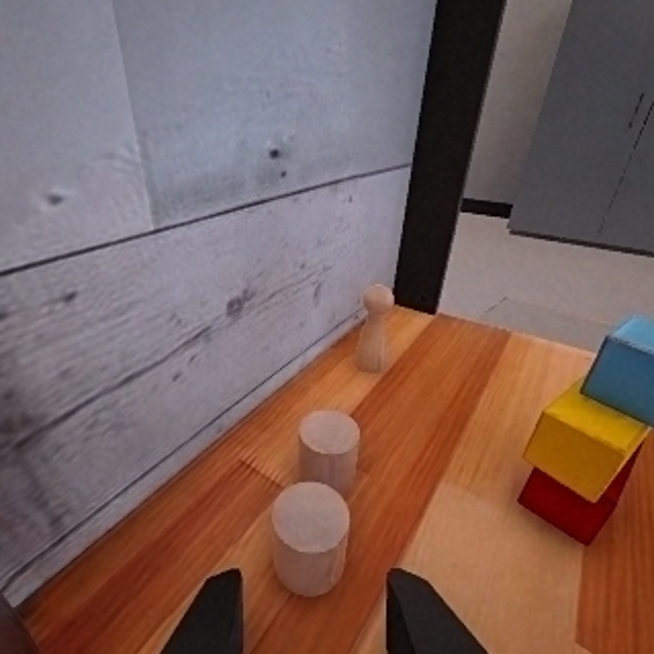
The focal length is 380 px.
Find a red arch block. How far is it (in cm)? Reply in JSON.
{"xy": [575, 511], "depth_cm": 16.2}
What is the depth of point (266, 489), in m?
0.189
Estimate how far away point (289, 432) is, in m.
0.221
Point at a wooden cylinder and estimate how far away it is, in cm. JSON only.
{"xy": [315, 505], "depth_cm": 14.8}
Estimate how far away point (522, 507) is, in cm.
18.0
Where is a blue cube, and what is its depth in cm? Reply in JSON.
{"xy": [642, 387], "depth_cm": 14.1}
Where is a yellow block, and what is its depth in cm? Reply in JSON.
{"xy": [589, 464], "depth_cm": 14.4}
